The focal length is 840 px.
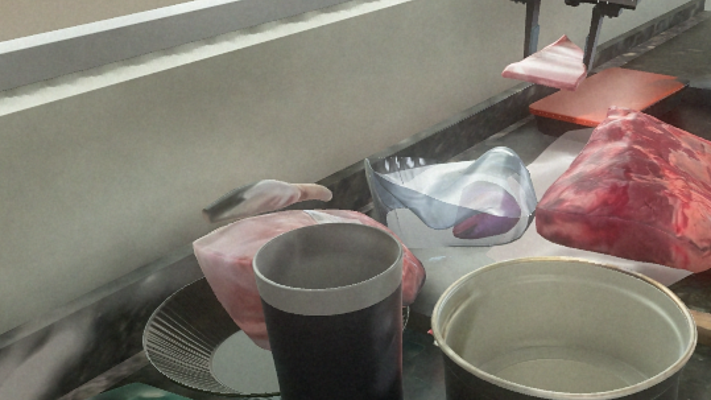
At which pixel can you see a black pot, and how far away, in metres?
[577,368], 0.641 metres

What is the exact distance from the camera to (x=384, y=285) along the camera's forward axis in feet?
1.744

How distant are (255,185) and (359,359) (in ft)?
0.864

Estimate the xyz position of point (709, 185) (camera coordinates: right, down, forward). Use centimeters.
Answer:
(38.3, -1.7, 87.2)

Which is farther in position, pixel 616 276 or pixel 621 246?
pixel 621 246

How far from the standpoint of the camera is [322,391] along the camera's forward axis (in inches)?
21.73

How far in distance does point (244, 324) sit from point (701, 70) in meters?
0.997

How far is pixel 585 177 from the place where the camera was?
875mm

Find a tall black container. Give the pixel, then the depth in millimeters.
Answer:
(337, 395), 552 millimeters

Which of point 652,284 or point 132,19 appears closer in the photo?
point 652,284

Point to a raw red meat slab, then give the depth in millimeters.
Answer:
[648,165], 871 millimeters

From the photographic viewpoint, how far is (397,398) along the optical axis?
584mm

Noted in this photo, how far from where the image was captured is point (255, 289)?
700 millimetres

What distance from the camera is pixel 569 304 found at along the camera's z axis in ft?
2.105

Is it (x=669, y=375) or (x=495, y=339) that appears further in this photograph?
(x=495, y=339)

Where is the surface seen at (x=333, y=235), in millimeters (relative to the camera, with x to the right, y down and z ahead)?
(-15, 26, 605)

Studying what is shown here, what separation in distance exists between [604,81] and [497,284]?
75.2 centimetres

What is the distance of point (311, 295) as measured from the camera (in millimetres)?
517

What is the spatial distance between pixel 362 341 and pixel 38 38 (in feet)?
1.409

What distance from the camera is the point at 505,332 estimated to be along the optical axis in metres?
0.653
